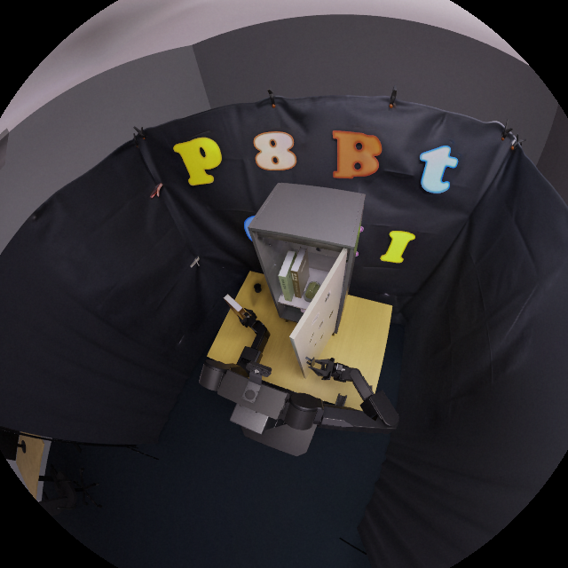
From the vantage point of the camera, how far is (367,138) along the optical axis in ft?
2.579

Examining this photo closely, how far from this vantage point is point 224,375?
2.751ft

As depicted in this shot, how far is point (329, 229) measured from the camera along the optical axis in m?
0.773

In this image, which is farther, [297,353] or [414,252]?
[414,252]

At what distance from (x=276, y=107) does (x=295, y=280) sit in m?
0.863

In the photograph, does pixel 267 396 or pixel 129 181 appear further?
pixel 129 181

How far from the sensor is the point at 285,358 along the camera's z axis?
4.878ft

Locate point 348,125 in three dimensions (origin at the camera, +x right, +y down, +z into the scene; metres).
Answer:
(0.276, -0.680, 0.781)

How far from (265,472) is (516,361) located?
212.0 centimetres

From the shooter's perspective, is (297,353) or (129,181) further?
(129,181)

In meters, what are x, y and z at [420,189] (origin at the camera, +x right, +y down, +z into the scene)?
(0.693, -0.480, 0.939)

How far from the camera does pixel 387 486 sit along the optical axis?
118.0 cm

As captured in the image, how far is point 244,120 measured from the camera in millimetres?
842

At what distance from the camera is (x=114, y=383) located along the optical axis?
4.181ft

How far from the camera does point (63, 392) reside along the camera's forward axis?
0.848 m

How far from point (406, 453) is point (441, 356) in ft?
2.624

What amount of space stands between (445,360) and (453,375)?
0.533 feet

